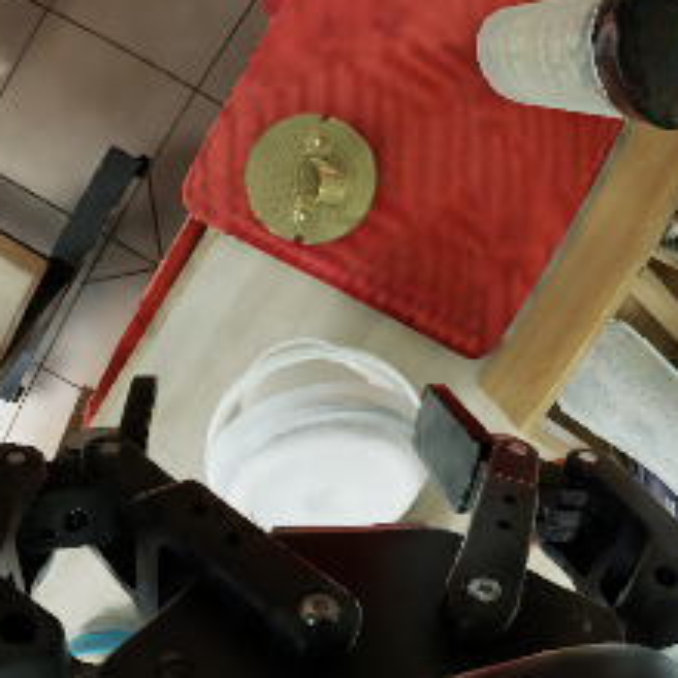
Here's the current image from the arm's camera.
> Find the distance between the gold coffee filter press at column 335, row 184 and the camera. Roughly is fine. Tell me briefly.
The gold coffee filter press at column 335, row 184 sits about 21 cm away.
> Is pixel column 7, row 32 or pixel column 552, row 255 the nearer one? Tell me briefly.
It looks like pixel column 552, row 255 is nearer.
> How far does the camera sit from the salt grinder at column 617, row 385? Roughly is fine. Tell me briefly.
It's about 27 cm away.
